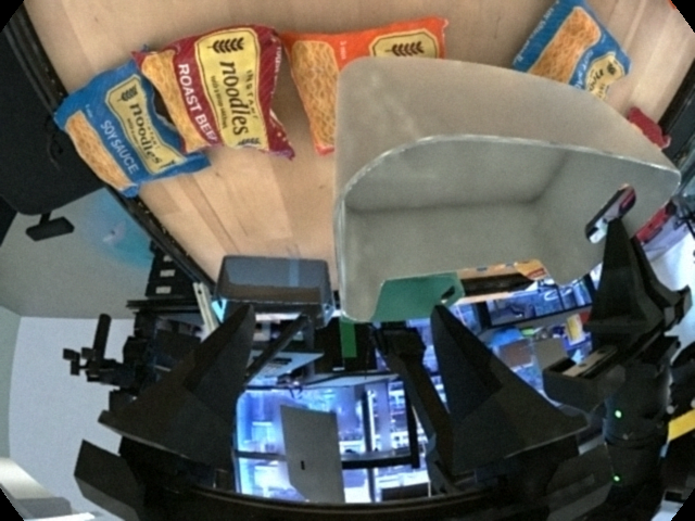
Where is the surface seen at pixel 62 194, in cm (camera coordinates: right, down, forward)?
(-73.6, -17.0, 46.1)

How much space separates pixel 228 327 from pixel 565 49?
0.290m

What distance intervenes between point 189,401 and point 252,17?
23.4 cm

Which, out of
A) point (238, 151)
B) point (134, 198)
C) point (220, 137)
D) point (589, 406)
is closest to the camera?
point (589, 406)

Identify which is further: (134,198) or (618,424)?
(134,198)

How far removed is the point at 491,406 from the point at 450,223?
0.528 ft

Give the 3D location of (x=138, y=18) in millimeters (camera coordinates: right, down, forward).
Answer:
(-160, -185, 120)

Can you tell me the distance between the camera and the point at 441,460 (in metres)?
0.310

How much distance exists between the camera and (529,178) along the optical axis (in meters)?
0.192

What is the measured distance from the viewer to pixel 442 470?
298 mm

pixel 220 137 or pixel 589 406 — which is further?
pixel 220 137

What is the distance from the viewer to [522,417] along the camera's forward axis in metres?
0.060

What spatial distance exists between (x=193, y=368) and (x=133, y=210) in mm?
318

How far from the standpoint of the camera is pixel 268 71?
152 millimetres

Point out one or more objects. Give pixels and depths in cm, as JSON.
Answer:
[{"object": "light grey plastic bin", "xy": [414, 159], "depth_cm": 17.0}]

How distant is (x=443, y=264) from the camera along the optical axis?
197 millimetres

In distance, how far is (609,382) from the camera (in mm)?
94

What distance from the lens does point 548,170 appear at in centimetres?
18.4
